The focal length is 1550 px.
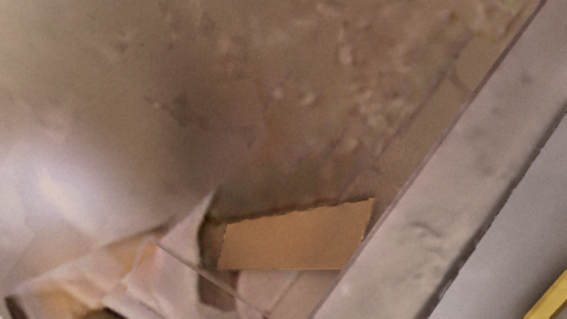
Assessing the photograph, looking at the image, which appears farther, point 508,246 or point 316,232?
point 316,232

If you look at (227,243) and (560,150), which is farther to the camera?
(227,243)

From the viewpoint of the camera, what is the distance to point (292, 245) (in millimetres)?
1223

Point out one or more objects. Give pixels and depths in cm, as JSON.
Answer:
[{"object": "orange-brown scrap", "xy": [322, 232], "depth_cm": 121.3}]

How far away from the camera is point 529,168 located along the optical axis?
64.9cm

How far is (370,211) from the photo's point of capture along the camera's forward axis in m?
1.196

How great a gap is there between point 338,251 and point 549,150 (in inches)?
22.53

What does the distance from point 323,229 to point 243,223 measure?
69 millimetres

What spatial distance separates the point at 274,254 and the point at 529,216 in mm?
593

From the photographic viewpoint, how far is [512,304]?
0.655m

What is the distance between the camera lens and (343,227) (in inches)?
47.46

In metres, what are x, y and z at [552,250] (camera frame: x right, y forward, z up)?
(0.112, 0.647, -0.038)

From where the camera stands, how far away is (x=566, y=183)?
0.644 m

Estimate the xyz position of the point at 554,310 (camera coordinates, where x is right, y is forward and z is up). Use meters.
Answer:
(0.111, 0.634, -0.062)

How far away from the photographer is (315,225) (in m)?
1.215

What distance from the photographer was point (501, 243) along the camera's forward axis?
0.655m

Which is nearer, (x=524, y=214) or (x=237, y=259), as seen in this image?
(x=524, y=214)
